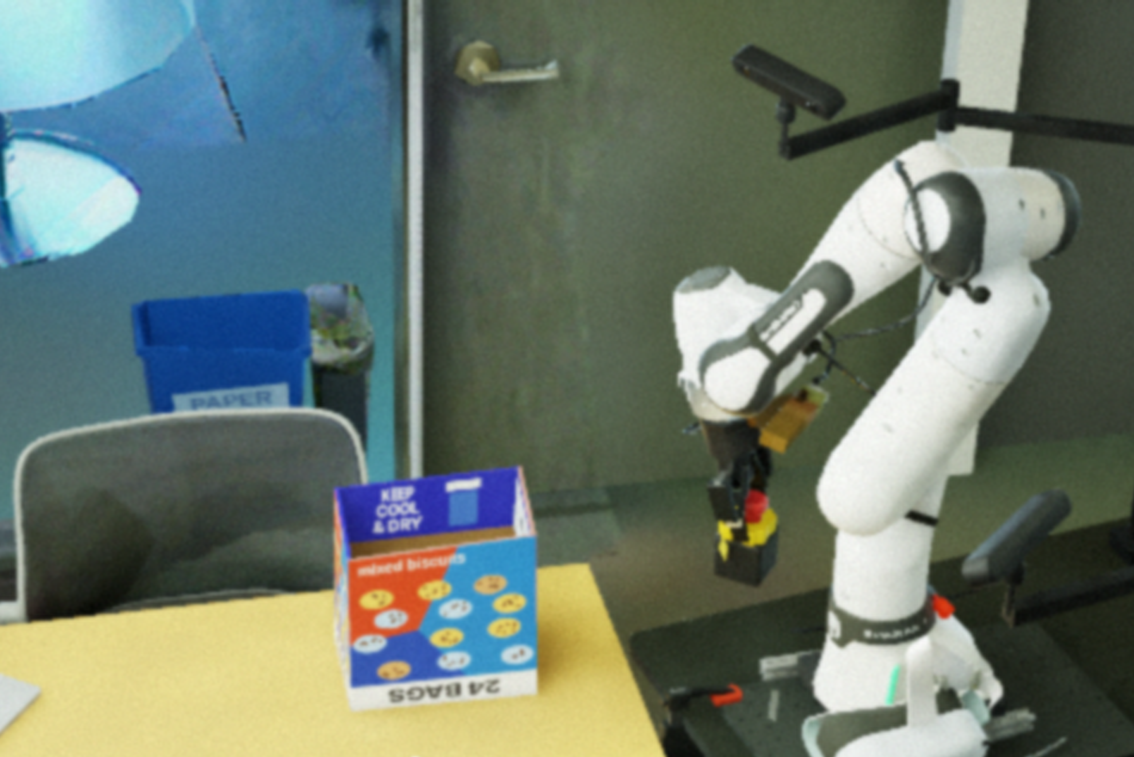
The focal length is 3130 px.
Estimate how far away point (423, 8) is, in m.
5.452
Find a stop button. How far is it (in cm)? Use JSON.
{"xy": [743, 567], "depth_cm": 395.1}
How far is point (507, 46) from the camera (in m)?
5.528
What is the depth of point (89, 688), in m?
3.917
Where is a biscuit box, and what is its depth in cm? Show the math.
Position in the image: (447, 622)
Edges: (425, 478), (446, 701)
Span in the image = √((446 − 425)² + (701 − 478)²) = 224 px
Physical span ≈ 28.0 cm
Distance = focal length × physical span ÷ span in the image = 3130 × 28.0 ÷ 224 = 391.2 cm
